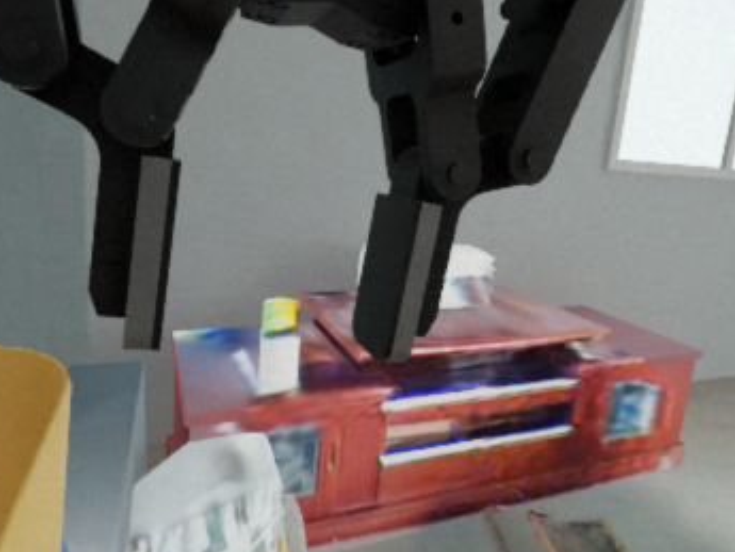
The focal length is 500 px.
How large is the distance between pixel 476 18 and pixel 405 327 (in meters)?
0.065

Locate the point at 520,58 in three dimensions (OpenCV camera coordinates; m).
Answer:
(0.037, -0.052, 0.118)

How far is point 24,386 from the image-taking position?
0.629 ft

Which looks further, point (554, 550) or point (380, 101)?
point (554, 550)

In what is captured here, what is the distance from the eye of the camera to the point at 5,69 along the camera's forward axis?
73 mm

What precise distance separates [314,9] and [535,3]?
53 mm

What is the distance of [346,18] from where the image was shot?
0.096 m

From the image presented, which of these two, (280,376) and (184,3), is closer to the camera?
(184,3)

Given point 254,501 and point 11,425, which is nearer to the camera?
point 11,425

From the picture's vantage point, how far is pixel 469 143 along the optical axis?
0.106 meters

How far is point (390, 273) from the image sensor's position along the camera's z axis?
0.113 m

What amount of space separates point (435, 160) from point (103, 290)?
0.231 feet

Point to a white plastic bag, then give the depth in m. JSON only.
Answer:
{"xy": [188, 533], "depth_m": 0.721}

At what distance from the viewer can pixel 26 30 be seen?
0.073m

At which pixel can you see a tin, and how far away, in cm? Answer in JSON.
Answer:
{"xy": [286, 335], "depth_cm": 113.9}

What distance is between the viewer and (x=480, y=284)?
157.9cm

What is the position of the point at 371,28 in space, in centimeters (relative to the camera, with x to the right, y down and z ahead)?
(0.1, -5.0, 9.7)

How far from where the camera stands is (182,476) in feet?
2.412

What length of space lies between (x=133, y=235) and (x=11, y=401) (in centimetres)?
15.2
